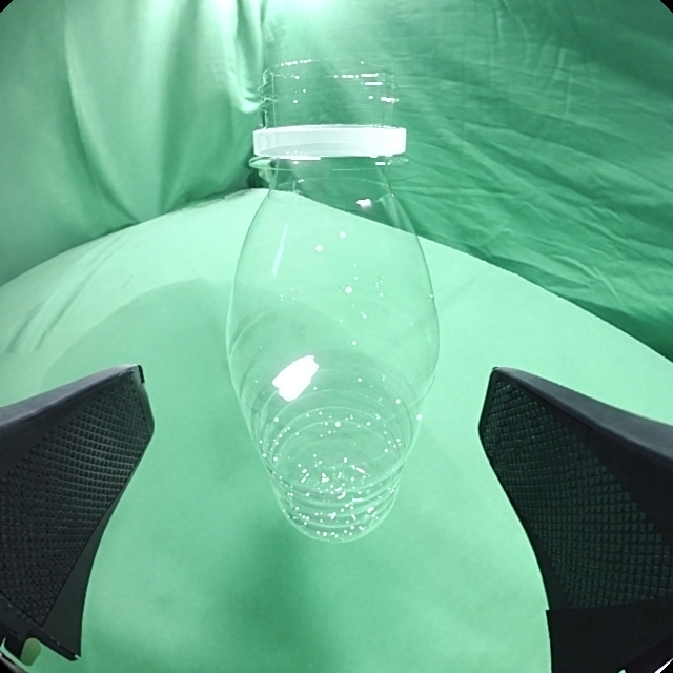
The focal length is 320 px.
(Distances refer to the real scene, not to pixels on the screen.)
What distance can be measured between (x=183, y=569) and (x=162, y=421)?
105 mm

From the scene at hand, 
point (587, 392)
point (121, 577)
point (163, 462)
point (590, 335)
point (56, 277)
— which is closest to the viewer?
point (121, 577)

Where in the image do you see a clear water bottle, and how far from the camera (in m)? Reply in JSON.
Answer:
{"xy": [325, 238], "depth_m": 0.054}

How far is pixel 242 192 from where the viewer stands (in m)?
0.683

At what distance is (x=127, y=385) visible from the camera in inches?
2.59

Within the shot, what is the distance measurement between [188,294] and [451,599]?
0.349 meters

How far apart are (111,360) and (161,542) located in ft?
0.590

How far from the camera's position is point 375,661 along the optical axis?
89mm

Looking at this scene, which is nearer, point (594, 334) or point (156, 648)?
point (156, 648)

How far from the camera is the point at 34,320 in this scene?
0.298m

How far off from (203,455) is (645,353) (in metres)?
0.433

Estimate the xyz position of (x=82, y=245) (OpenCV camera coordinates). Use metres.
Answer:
(-0.530, -0.190, 0.507)

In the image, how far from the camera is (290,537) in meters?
0.141

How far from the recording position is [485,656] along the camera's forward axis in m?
0.084

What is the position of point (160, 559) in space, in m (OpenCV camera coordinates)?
(-0.093, 0.117, 0.123)

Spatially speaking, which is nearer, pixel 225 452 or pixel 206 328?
pixel 225 452

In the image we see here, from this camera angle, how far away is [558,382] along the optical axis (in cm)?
21.8

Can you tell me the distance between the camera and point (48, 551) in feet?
0.103
